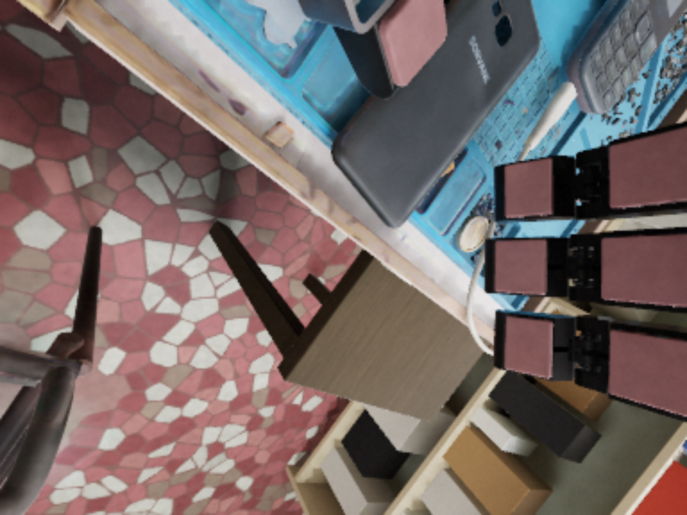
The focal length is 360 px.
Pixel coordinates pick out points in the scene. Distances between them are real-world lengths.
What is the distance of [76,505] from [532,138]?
144.9 centimetres

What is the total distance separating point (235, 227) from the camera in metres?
0.942

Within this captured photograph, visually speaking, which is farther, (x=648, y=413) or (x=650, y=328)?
(x=648, y=413)

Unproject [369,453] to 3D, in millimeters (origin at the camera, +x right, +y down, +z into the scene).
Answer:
(97, 729, 1330)

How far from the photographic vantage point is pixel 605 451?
1.078m

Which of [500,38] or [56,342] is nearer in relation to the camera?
[500,38]

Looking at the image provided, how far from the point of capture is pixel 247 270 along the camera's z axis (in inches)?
26.90

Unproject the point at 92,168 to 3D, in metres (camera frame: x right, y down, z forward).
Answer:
(-0.520, -0.184, 0.737)

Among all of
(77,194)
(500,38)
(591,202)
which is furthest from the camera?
(77,194)

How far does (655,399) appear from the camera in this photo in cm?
11.8

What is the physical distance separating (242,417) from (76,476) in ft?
1.533

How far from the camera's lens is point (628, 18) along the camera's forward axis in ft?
0.613

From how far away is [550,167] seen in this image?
5.82 inches

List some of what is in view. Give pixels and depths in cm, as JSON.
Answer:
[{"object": "dark grey keypad phone", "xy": [594, 83], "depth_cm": 19.5}, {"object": "white cable", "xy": [553, 106], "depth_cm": 19.3}]

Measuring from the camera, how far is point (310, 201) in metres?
0.139

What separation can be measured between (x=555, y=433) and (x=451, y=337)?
602mm

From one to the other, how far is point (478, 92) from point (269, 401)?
1.281m

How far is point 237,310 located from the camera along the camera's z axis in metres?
1.044
